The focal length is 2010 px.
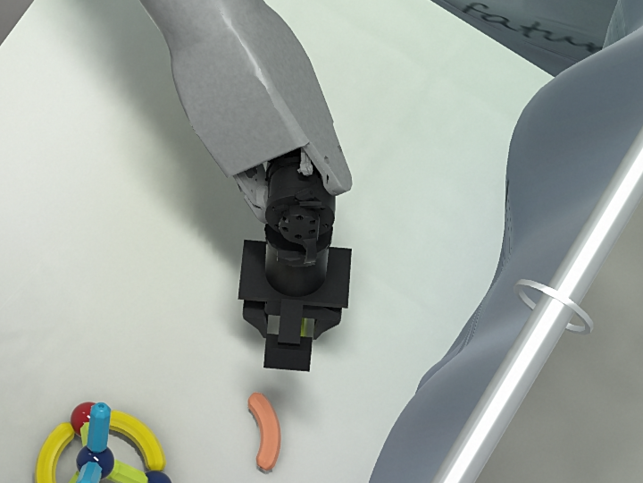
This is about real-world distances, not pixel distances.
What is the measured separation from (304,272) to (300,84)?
18.4 cm

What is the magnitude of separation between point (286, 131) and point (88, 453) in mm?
353

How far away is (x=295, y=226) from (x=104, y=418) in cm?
24.3

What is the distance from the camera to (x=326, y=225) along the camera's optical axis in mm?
1775

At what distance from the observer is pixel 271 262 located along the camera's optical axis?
1840 mm

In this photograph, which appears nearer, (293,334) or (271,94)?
(271,94)

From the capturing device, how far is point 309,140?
172.9 centimetres

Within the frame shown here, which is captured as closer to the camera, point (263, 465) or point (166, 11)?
point (166, 11)

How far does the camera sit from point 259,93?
1.71 m

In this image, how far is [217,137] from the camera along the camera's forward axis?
1745 millimetres

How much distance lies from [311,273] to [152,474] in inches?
9.79

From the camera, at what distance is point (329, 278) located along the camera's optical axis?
6.153 ft

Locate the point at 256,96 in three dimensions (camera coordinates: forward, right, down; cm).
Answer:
(171.3, -5.5, -12.3)

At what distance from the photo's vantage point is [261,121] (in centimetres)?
172.3

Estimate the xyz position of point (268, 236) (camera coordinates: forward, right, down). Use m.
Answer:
(1.819, -0.048, -0.004)

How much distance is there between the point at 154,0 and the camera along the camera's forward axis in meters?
1.71

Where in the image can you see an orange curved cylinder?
(257,400)
